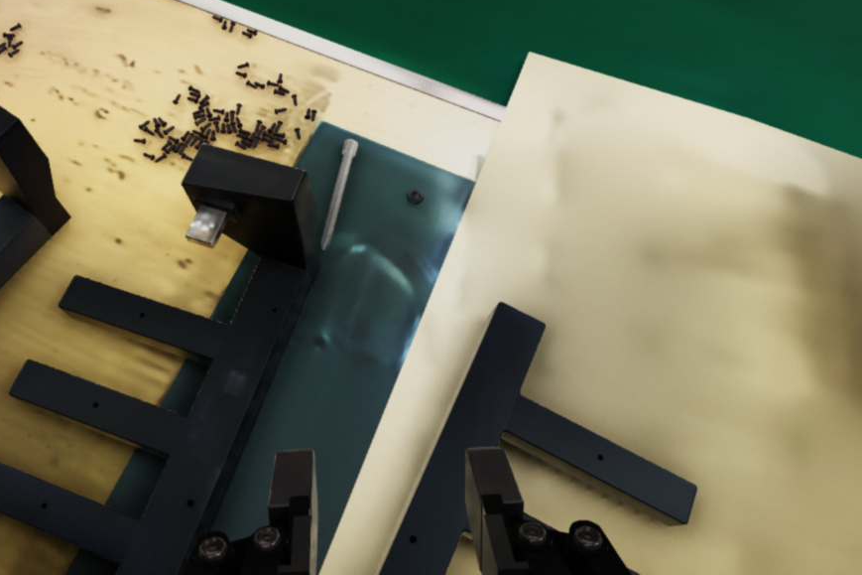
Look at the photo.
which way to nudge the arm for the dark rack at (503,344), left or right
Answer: Right.
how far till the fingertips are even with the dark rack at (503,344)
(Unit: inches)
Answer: About 5.6 in.
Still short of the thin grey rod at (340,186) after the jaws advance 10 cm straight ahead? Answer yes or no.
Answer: Yes.
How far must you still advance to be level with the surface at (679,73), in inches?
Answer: About 10.8 in.
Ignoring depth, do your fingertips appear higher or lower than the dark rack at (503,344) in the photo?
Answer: Lower.
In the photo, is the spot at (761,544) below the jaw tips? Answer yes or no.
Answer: Yes.
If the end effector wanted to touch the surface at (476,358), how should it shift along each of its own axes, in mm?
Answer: 46 mm right, 53 mm down, 138 mm forward.
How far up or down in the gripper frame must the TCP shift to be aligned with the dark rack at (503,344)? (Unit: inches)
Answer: 1.9 in down.
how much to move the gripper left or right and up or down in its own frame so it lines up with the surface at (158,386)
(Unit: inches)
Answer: 3.5 in left, 2.9 in down.
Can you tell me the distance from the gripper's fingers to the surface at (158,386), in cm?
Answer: About 19.3 cm.
